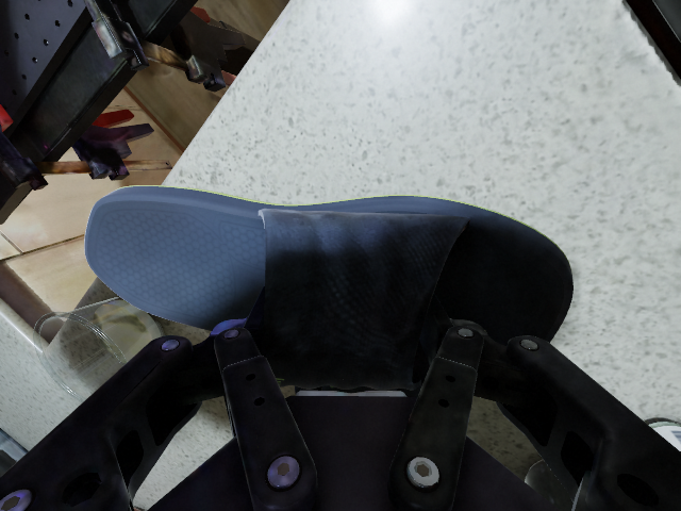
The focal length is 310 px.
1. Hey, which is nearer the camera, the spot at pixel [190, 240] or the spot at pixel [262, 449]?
the spot at pixel [262, 449]
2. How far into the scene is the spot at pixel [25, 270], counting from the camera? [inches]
22.8 in
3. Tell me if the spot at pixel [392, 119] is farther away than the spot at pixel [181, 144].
no
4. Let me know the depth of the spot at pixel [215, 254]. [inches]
7.3 in
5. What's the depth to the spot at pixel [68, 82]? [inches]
12.7 in
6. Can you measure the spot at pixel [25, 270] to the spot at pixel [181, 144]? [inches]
33.2 in
